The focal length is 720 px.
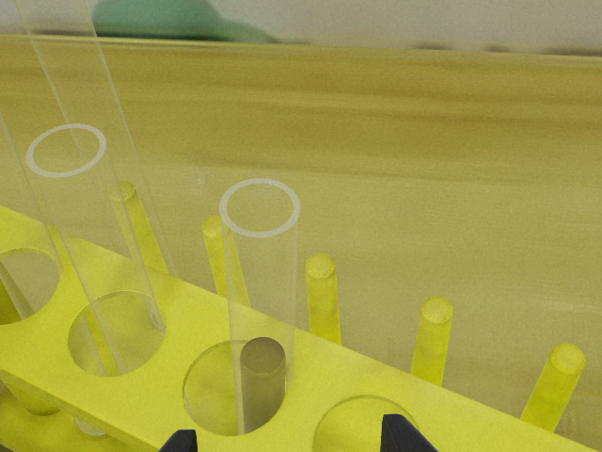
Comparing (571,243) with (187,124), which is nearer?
(571,243)

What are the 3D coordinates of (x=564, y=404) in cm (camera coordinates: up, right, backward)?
(-4.4, 6.5, -17.9)

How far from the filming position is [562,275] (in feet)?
0.910

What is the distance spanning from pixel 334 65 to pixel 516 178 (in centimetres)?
11.1

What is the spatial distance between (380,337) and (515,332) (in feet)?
0.161

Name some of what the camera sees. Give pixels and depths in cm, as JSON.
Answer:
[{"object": "empty glass test tube", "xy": [118, 259], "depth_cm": 14.6}]

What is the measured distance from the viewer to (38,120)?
1.154 ft

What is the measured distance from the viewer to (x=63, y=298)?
0.176m

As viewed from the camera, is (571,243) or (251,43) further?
(251,43)

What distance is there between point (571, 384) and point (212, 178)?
191 millimetres

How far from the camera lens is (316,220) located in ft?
0.990

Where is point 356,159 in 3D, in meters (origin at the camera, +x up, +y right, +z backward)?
(0.030, 0.025, -0.322)

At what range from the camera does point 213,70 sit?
367mm

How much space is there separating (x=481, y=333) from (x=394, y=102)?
0.420ft

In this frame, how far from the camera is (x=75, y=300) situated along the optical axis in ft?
0.575

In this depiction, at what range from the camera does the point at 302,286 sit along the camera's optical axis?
282 millimetres

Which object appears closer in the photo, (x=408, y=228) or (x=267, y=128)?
(x=408, y=228)

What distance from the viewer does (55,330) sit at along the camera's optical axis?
0.560 ft
